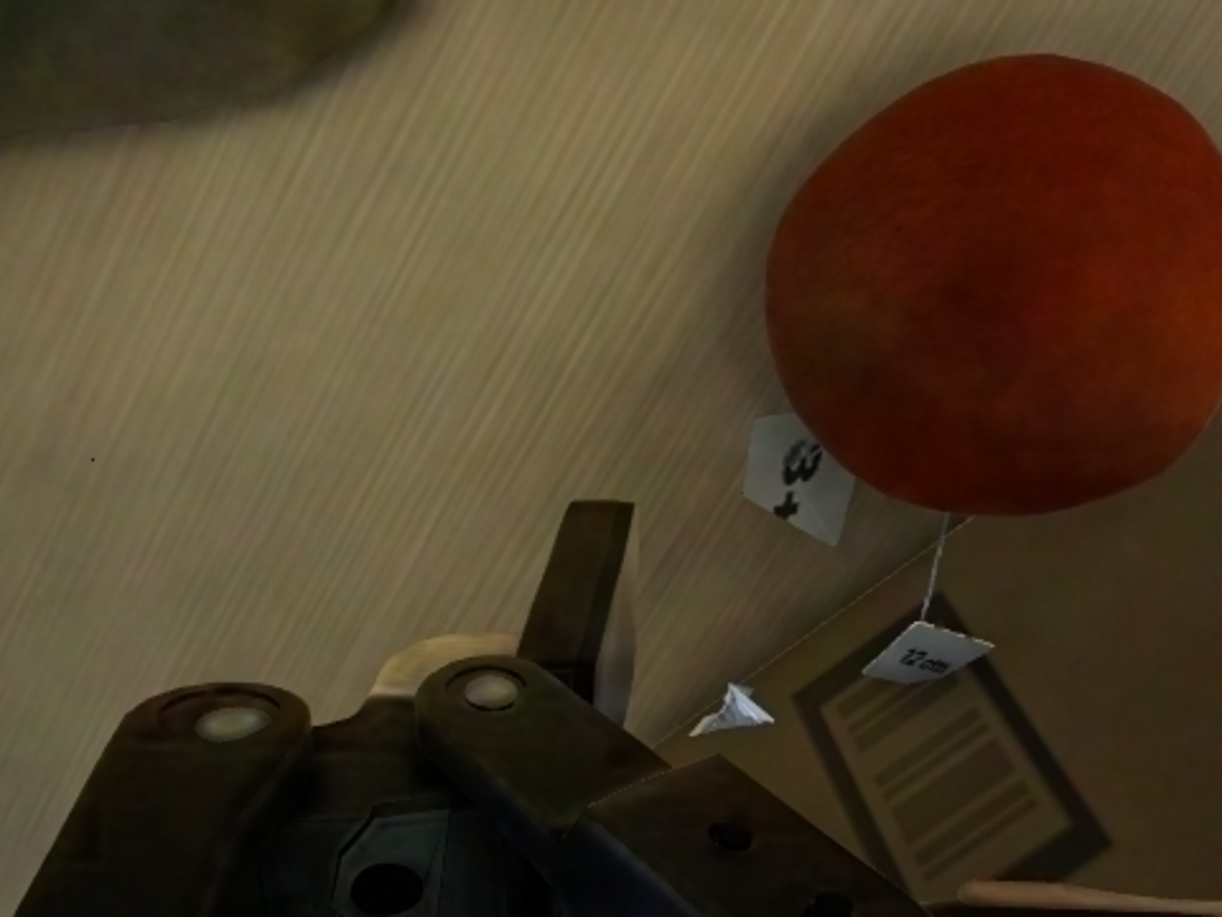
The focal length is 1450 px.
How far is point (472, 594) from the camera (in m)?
0.281
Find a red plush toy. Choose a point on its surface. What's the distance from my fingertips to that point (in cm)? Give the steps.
Where the fingertips would meet: pixel (1003, 550), depth ≈ 17.0 cm
Red plush toy: pixel (1039, 309), depth ≈ 20.5 cm
Ahead = object depth - fingertip depth = 20.5 - 17.0 = 3.5 cm
Right of the fingertips ≈ 1.1 cm
Down from the fingertips ≈ -3.2 cm
Total distance = √(ahead² + right² + down²) = √(3.5² + 1.1² + (-3.2)²) = 4.9 cm
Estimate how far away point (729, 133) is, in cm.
25.0
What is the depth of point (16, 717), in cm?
26.8
